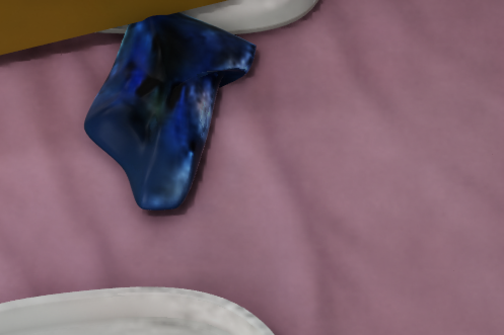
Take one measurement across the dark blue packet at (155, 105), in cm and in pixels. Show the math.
True size ≈ 5.6 cm
Endpoints: (105, 80), (207, 131)
Size in pixels = sqrt((207 - 105)^2 + (131 - 80)^2) = 114 px
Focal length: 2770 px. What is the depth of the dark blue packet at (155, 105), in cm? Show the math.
Distance from the camera = focal length * true size / size in pixels = 2770 * 5.6 / 114 = 136.1 cm
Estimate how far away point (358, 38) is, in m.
1.318
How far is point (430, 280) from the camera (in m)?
1.238
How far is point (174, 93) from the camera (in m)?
1.282
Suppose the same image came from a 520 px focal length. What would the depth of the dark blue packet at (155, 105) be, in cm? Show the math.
Distance from the camera = focal length * true size / size in pixels = 520 * 5.6 / 114 = 25.5 cm
